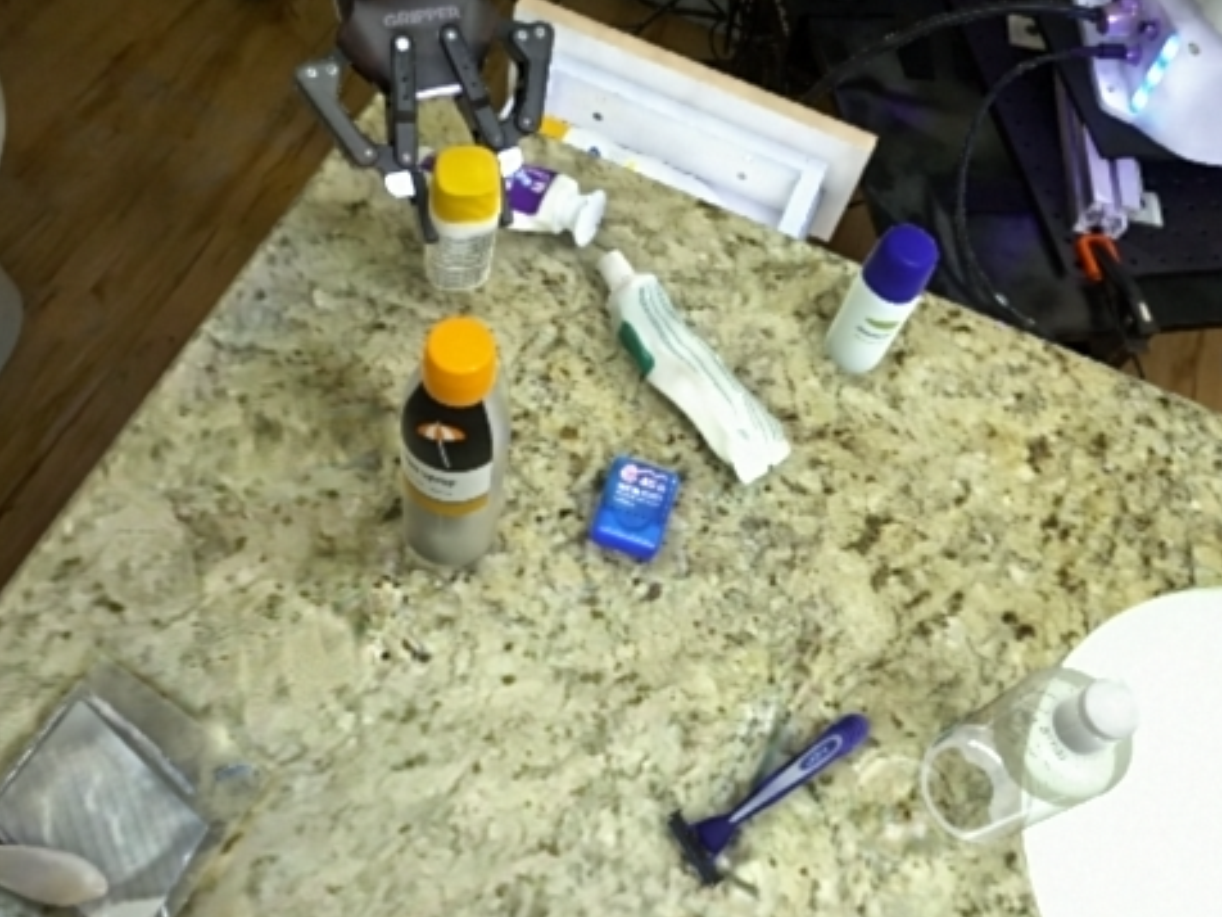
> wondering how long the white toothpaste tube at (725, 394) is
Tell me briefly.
Somewhere around 144 millimeters.
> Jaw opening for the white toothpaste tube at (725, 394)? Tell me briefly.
Maybe 40 millimeters.
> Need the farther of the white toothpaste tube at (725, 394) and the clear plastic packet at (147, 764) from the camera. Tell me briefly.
The white toothpaste tube is more distant.
